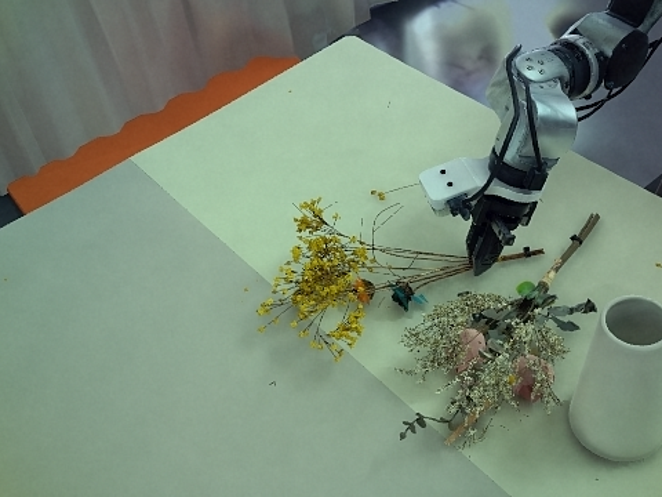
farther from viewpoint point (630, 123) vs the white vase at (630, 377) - Point (630, 123)
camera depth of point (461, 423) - 72 cm
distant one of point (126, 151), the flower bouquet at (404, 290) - Point (126, 151)
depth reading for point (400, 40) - 266 cm
